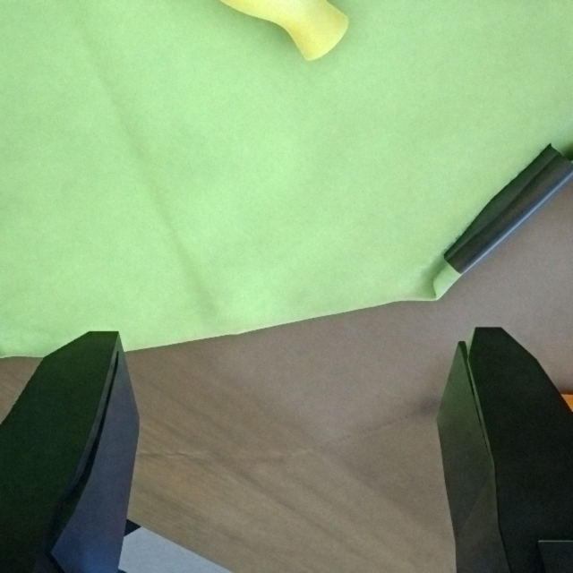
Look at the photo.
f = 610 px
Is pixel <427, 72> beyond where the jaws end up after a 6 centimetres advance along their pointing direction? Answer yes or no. Yes.
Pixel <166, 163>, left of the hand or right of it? left
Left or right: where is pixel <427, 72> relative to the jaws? right
